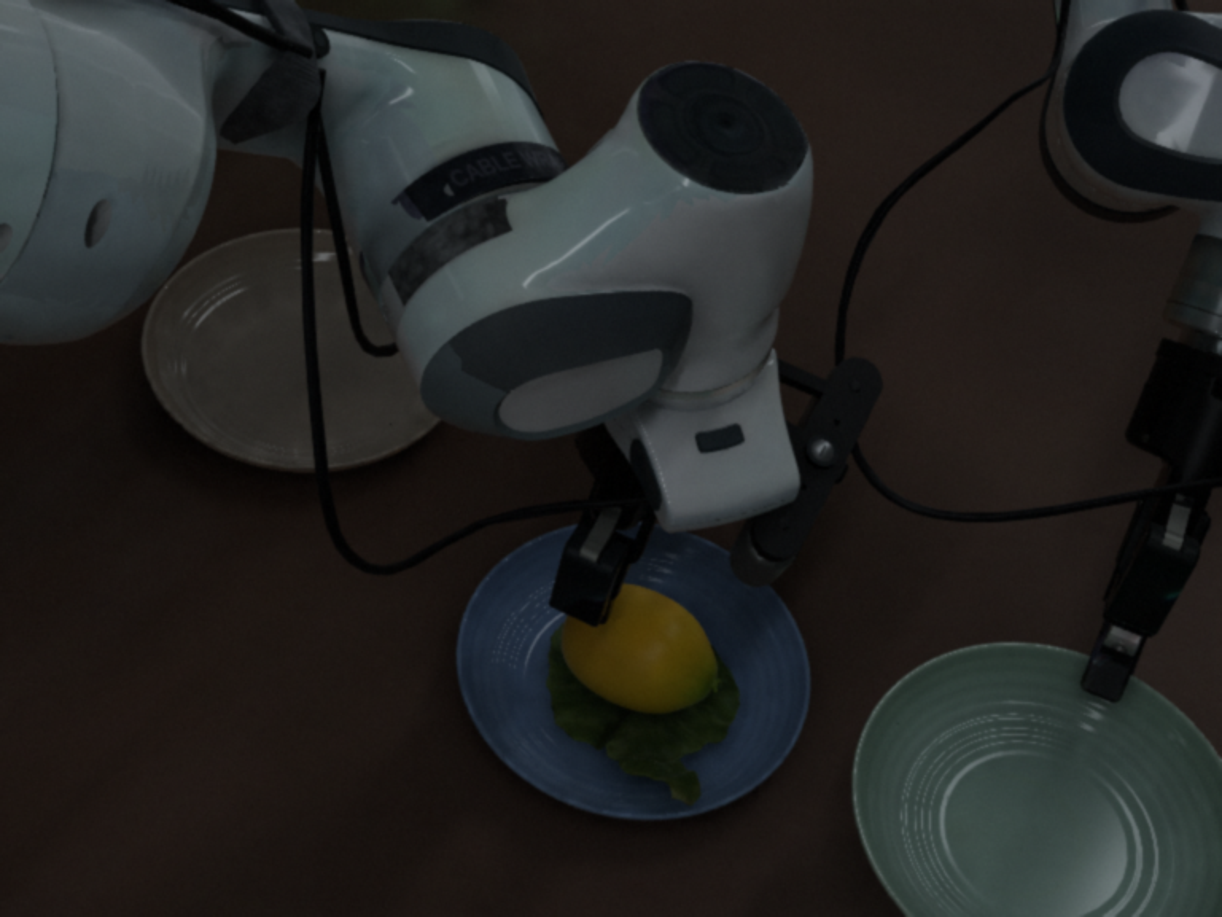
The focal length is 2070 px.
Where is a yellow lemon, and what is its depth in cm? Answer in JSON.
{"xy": [672, 663], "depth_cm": 110.5}
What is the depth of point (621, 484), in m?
0.98
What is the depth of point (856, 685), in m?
1.19
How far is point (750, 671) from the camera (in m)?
1.18
